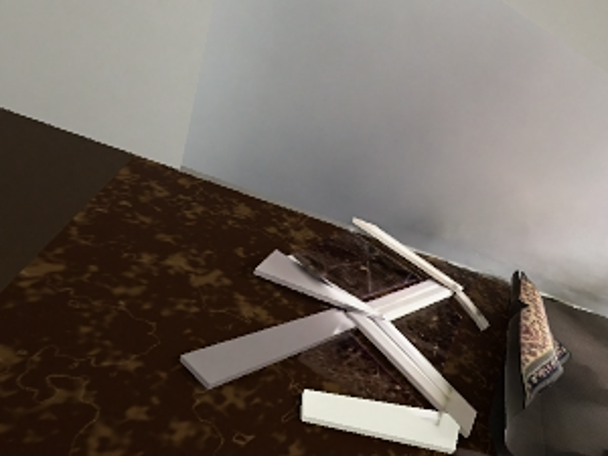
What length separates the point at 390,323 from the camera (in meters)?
0.974

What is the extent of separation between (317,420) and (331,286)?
353 mm

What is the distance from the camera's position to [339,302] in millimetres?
976

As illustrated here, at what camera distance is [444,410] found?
0.791 metres

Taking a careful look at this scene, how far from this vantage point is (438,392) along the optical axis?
0.827 m

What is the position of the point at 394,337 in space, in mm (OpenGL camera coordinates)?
(201, -256, -936)

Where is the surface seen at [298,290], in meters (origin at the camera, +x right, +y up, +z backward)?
(-0.004, -0.150, -0.987)

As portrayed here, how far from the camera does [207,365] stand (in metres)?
0.758

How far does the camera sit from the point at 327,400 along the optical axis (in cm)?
75.0

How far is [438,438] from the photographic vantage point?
0.730 m

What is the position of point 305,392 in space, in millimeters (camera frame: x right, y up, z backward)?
(3, -296, -755)

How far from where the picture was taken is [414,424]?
0.746 metres

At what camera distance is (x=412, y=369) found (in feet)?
2.833

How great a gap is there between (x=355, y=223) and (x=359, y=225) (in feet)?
0.047

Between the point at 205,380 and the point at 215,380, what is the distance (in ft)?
0.048
